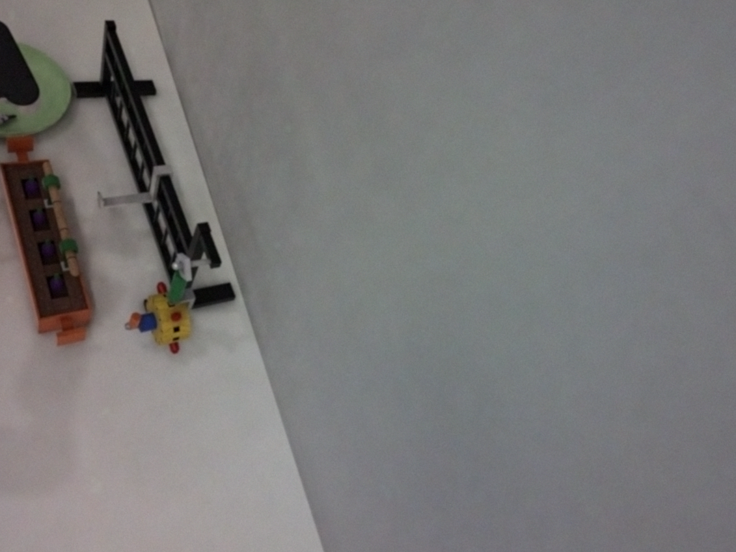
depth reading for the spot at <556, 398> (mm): 456
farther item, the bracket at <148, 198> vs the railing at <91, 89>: railing
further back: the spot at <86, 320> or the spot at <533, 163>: spot at <86, 320>
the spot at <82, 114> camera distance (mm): 1045
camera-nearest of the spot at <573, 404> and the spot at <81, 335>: spot at <573, 404>
